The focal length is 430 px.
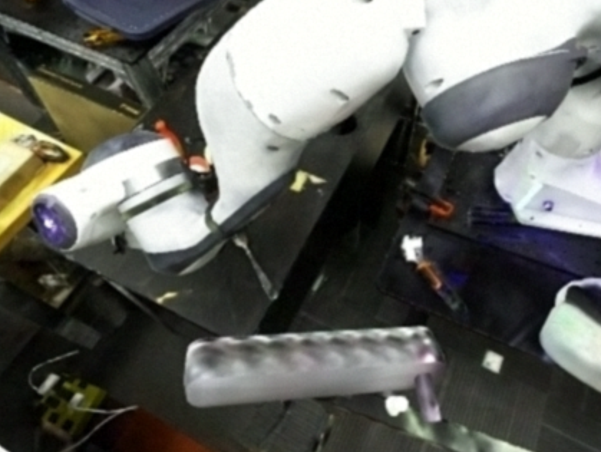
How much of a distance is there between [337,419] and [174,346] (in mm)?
606

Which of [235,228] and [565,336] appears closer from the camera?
[235,228]

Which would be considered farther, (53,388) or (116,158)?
(53,388)

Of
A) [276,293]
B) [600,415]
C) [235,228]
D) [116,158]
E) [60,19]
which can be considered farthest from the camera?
[600,415]

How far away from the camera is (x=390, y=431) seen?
132.5 cm

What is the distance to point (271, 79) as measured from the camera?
301 mm

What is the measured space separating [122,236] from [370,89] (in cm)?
49.9

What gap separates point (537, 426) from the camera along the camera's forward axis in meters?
1.290

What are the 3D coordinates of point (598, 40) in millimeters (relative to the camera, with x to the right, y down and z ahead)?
(242, -150, 336)

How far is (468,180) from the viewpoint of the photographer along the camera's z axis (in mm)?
834

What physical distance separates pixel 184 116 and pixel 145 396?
0.949 m

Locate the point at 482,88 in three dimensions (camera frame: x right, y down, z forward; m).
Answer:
(0.122, -0.092, 0.282)

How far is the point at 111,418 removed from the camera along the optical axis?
1.426 meters

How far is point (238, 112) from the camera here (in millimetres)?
333

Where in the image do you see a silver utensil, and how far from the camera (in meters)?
(243,240), 0.839 meters

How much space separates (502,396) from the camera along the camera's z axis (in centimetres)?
134.0

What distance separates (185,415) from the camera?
55.38 inches

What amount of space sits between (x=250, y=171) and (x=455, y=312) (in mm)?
499
